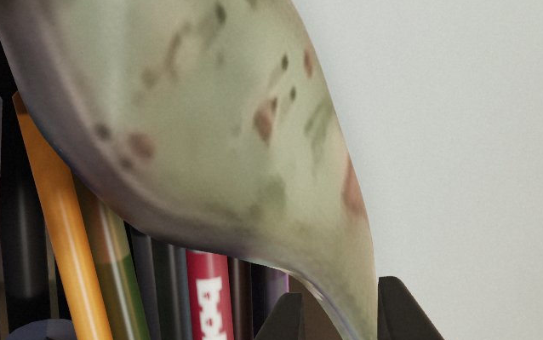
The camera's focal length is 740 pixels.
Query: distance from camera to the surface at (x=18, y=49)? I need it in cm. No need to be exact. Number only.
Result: 12
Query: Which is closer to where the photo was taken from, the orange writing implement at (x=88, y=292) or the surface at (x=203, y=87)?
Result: surface at (x=203, y=87)
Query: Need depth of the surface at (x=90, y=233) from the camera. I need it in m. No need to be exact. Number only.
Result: 0.16
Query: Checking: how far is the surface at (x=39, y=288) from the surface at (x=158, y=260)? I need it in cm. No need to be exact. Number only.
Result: 4
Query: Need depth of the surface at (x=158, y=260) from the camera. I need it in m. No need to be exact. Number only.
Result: 0.17
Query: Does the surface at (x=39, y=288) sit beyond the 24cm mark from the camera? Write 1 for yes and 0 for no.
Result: 0
